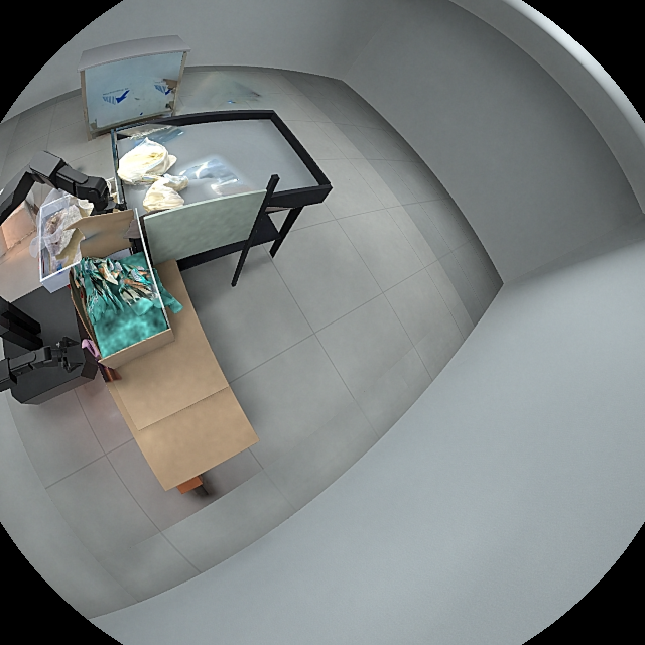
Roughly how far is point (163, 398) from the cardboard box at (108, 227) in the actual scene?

25.8 inches

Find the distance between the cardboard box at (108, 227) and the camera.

24.9 inches

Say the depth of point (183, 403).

34.2 inches

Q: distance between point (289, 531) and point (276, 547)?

5.7 inches

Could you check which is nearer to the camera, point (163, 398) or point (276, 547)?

Point (163, 398)

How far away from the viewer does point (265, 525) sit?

51.6 inches

